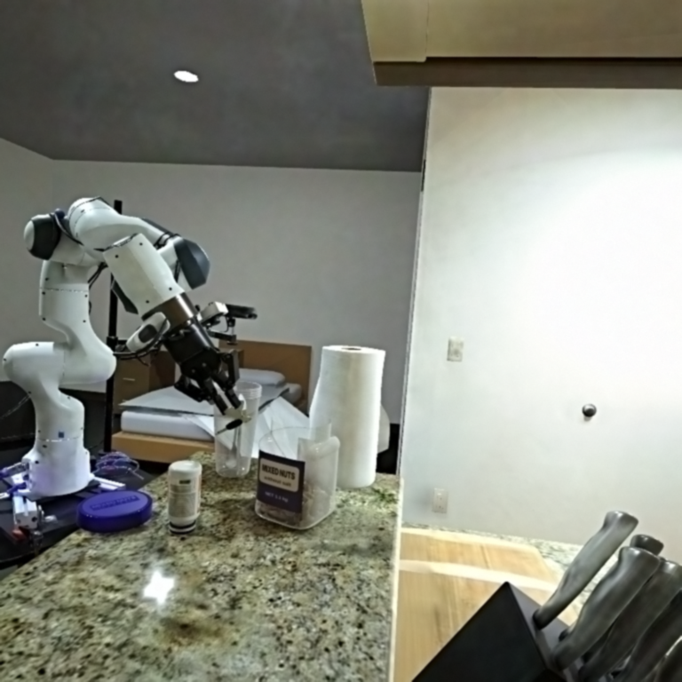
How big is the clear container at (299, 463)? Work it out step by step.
True span ~ 20.5 cm
Opposite edges: (293, 528), (301, 412)
Apparent span = sqrt((301 - 293)**2 + (528 - 412)**2) = 116 px
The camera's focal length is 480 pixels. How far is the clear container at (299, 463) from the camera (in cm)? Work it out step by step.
Depth = focal length * true span / apparent span = 480 * 20.5 / 116 = 84.8 cm
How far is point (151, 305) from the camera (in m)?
0.807
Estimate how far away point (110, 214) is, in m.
1.022
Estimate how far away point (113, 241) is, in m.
1.007
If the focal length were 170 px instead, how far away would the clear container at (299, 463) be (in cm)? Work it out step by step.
Depth = focal length * true span / apparent span = 170 * 20.5 / 116 = 30.0 cm
